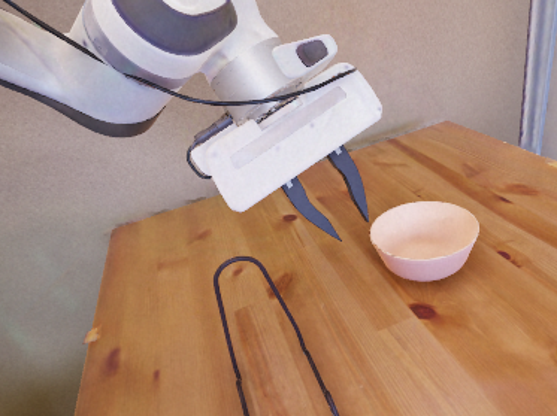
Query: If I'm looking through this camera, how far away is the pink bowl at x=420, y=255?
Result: About 52.5 centimetres from the camera.
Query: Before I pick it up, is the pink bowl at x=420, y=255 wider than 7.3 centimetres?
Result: Yes
